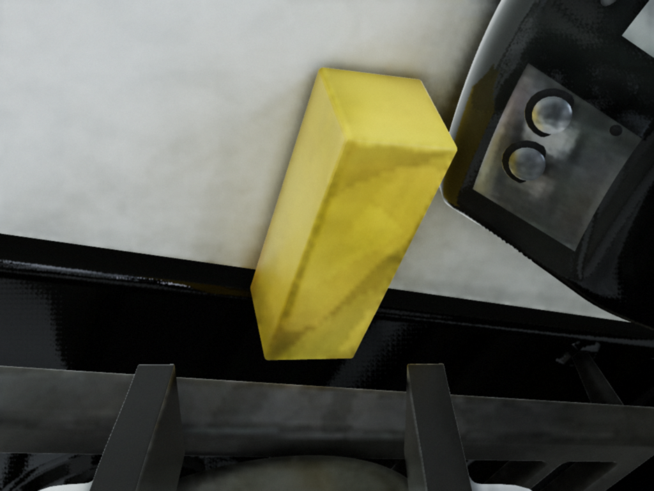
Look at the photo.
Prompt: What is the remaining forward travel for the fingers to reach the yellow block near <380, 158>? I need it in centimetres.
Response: In the pointing direction, the distance still to close between the jaws and the yellow block near <380, 158> is 3.5 cm.

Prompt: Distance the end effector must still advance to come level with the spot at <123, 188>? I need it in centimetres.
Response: Counting only the direction the gripper points, the spot at <123, 188> is ahead of the jaw tips by 5.5 cm.

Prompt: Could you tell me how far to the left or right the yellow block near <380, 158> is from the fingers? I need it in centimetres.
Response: The TCP must translate sideways to align with the yellow block near <380, 158>, by 1.8 cm right.

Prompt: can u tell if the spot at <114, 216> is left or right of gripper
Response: Relative to the gripper, the spot at <114, 216> is on the left.

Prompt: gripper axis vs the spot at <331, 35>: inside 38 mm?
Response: no

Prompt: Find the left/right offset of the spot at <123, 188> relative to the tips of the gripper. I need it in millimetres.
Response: To line the gripper up with the spot at <123, 188>, it needs to move 44 mm left.

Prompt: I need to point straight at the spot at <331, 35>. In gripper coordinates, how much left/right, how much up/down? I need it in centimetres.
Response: The alignment correction needed for the spot at <331, 35> in the end effector's frame is 0.8 cm right and 5.8 cm up.

